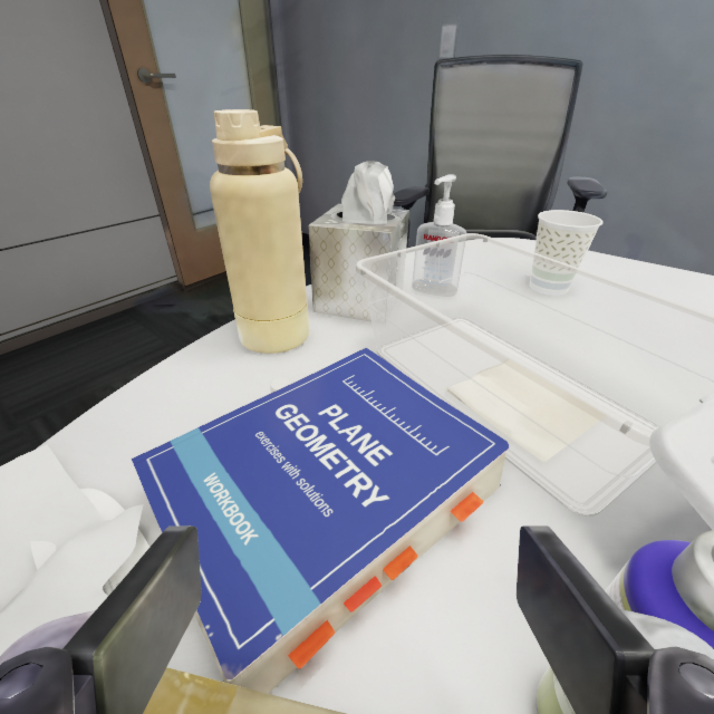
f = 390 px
How far does the yellow bottle @ x=267, y=254 extend at its longest? Reply in plain English. -> Looks like 8 inches.
Tell me if the yellow bottle @ x=267, y=254 is wider than 5.8 inches. Answer yes or no. -> No.
What distance is there between the tissue @ x=374, y=199 and the blue book @ x=285, y=521? Reply in plain English. -> The distance is about 16 inches.
Say which is more distant from the camera: the tissue @ x=374, y=199 or the yellow bottle @ x=267, y=254. Reply in plain English. -> I think the tissue.
Which is the closer of the two, the blue book or the hand sanitizer bottle @ x=445, y=218? Reply in plain English. -> The blue book sits closer.
